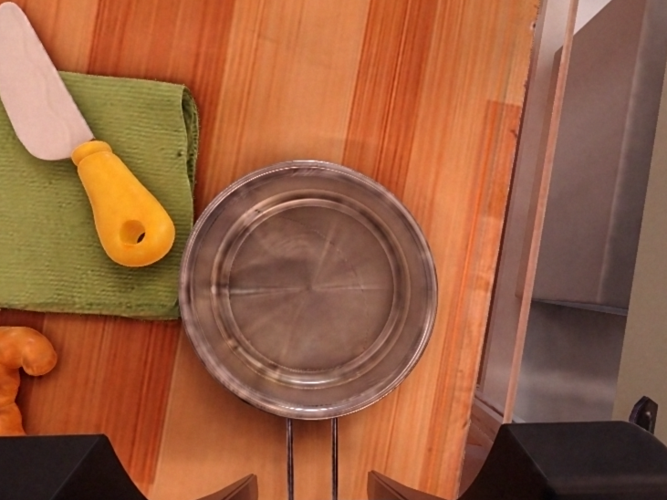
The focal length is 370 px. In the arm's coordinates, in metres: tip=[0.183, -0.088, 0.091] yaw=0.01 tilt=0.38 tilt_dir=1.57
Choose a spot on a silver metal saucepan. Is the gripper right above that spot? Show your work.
Silver metal saucepan: at (330, 319)
Spot straight below the gripper: (312, 454)
Offset right in the image ~ 0.010 m
Offset up in the image ~ 0.063 m
Image right, in the arm's axes = (cos(yaw), sin(yaw)) = (cos(0.01), sin(0.01)) = (1.000, 0.010)
Image up, in the arm's axes = (-sin(yaw), cos(yaw)) = (-0.010, 1.000)
Move = offset right * image right + offset up * image up = 0.010 * (1.000, 0.010) + 0.063 * (-0.010, 1.000) = (0.009, 0.063) m
Goal = tip + move = (0.183, -0.088) + (0.009, 0.063) = (0.192, -0.025) m
Length of the move = sqrt(0.009**2 + 0.063**2) = 0.064 m
Lined up (within 0.02 m)? 0.064 >= 0.02, so no
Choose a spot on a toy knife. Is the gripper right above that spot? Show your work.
Toy knife: at (24, 89)
Spot straight below the gripper: (312, 454)
Offset right in the image ~ -0.116 m
Offset up in the image ~ 0.161 m
Image right, in the arm's axes = (cos(yaw), sin(yaw)) = (cos(0.01), sin(0.01)) = (1.000, 0.010)
Image up, in the arm's axes = (-sin(yaw), cos(yaw)) = (-0.010, 1.000)
Move = offset right * image right + offset up * image up = -0.116 * (1.000, 0.010) + 0.161 * (-0.010, 1.000) = (-0.118, 0.160) m
Goal = tip + move = (0.183, -0.088) + (-0.118, 0.160) = (0.065, 0.072) m
Length of the move = sqrt((-0.118)**2 + 0.160**2) = 0.199 m
Lined up (within 0.02 m)? 0.199 >= 0.02, so no
